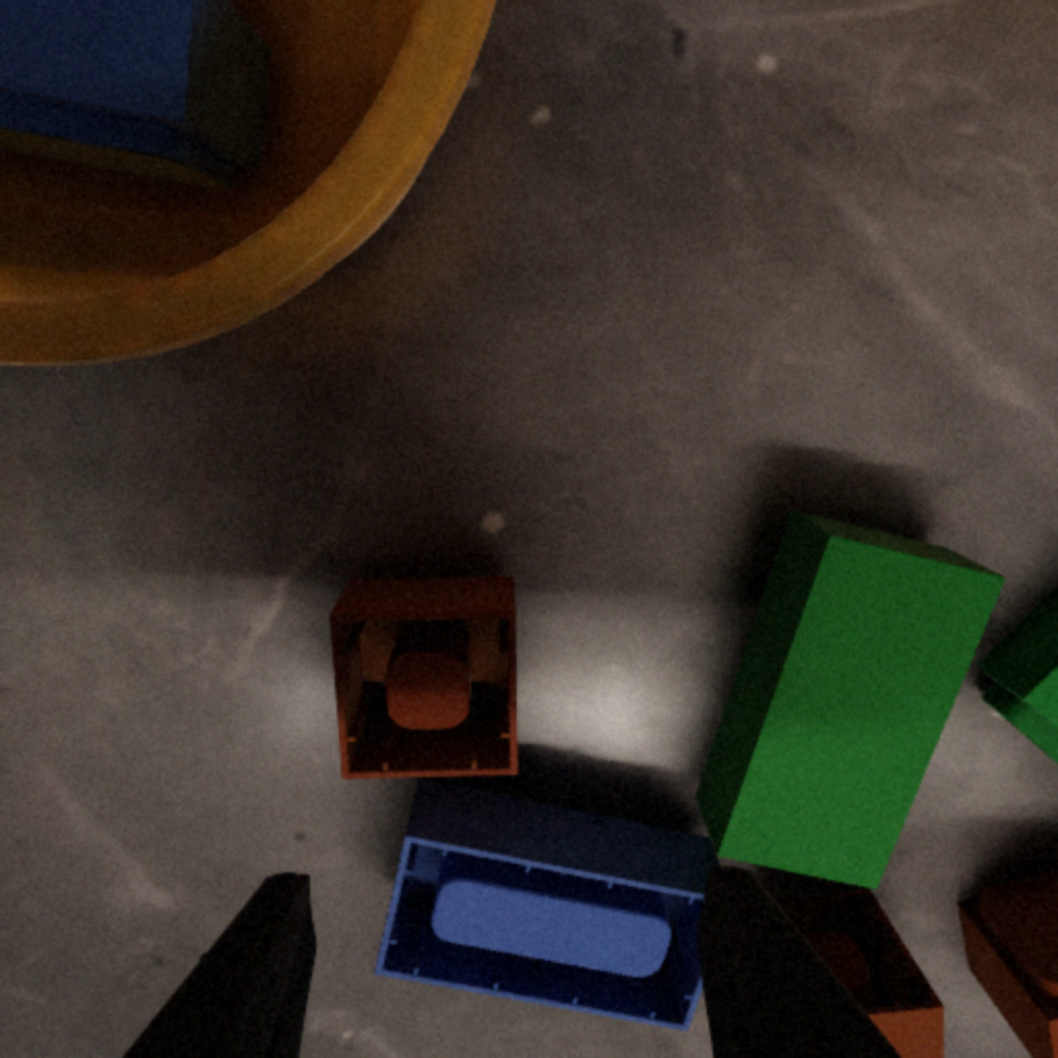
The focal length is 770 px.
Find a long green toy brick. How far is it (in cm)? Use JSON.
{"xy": [844, 736], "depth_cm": 13.9}
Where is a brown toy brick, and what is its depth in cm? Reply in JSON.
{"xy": [445, 707], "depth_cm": 13.9}
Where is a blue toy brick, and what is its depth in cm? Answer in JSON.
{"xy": [620, 904], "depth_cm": 15.2}
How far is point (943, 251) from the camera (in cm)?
14.2
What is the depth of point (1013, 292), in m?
0.144
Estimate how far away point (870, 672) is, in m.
0.136
